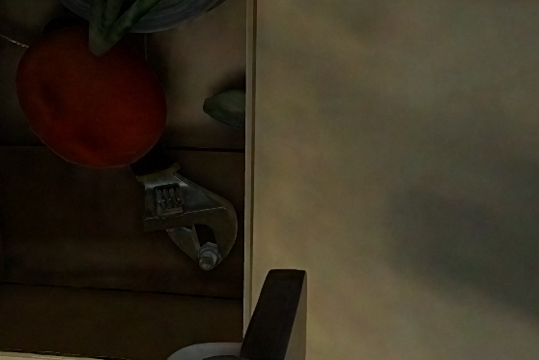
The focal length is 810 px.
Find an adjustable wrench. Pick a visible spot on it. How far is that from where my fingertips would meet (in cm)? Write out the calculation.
Where the fingertips would meet: pixel (518, 301), depth ≈ 16.6 cm
Adjustable wrench: pixel (179, 228), depth ≈ 50.1 cm
Forward = object depth - fingertip depth = 50.1 - 16.6 = 33.5 cm
Right of the fingertips ≈ -11.7 cm
Down from the fingertips ≈ -3.4 cm
Straight-line distance = √(forward² + right² + down²) = √(33.5² + (-11.7)² + (-3.4)²) = 35.6 cm
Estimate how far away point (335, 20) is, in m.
0.182
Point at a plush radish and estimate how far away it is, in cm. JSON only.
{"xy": [111, 80], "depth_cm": 40.6}
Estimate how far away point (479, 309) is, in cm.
17.0
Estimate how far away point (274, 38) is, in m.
0.203
